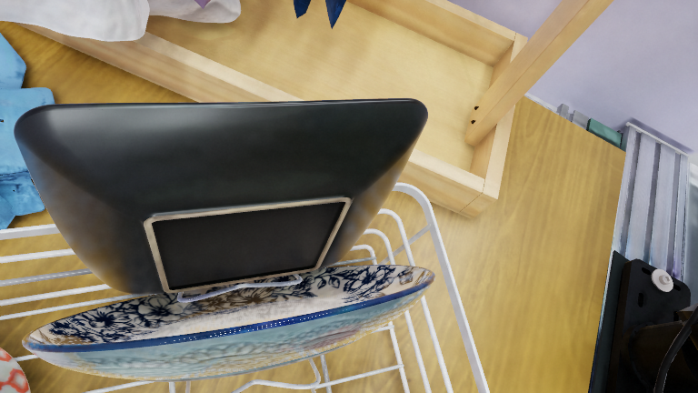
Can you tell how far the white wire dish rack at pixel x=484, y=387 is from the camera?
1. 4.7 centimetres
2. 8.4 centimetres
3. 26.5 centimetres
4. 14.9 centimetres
3
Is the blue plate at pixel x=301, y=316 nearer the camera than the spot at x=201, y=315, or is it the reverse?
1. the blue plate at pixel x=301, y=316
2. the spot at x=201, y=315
1
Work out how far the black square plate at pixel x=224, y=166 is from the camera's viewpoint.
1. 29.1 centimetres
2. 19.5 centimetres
2
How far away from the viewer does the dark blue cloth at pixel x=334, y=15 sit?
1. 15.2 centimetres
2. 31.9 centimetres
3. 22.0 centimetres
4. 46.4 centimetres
2
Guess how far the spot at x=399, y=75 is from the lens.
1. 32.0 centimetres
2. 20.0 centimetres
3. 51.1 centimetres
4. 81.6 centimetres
3
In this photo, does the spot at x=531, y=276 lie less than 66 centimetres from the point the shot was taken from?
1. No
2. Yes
2
